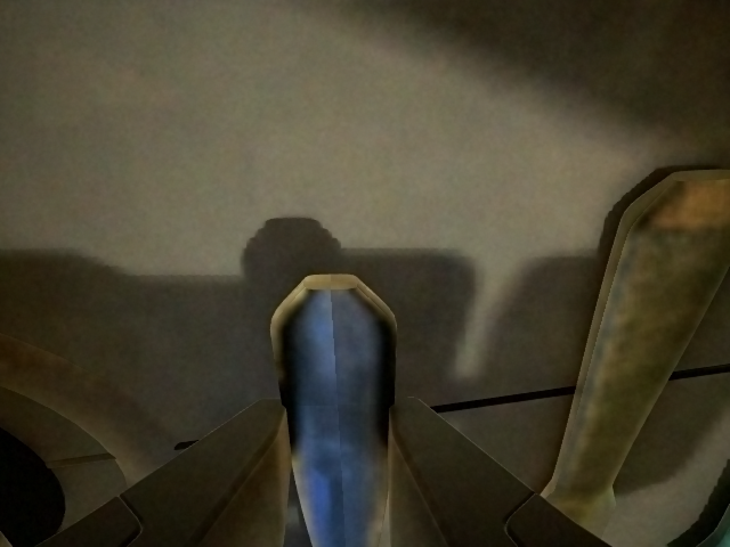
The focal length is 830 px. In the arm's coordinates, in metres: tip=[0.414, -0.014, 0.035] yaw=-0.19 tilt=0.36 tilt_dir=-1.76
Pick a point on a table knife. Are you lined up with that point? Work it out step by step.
Table knife: pixel (659, 288)
Going straight down, the gripper lands at: (350, 302)
Gap right in the picture ≈ 0.044 m
Gap up in the picture ≈ 0.009 m
Picture right, in the arm's axes = (cos(yaw), sin(yaw)) = (cos(-0.19), sin(-0.19)) = (0.982, -0.189)
Picture up, in the arm's axes = (-sin(yaw), cos(yaw)) = (0.189, 0.982)
Move = gap right * picture right + gap up * picture up = 0.044 * (0.982, -0.189) + 0.009 * (0.189, 0.982) = (0.045, 0.001) m
New position = tip + move = (0.414, -0.014) + (0.045, 0.001) = (0.459, -0.013) m
Distance to move = sqrt(0.045^2 + 0.001^2) = 0.045 m
Lined up (within 0.02 m)? 0.045 >= 0.02, so no
